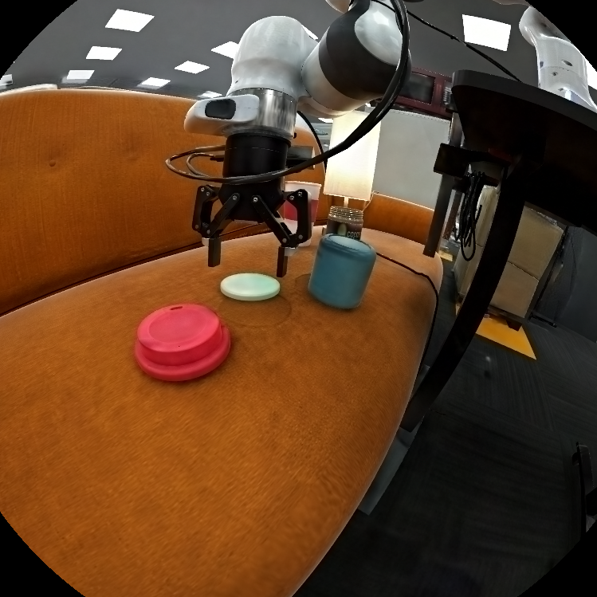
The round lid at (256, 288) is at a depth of 34.5cm.
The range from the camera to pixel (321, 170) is 105.4cm.
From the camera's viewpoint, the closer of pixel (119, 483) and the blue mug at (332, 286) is pixel (119, 483).
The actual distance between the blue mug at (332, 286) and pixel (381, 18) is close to 33.2cm.
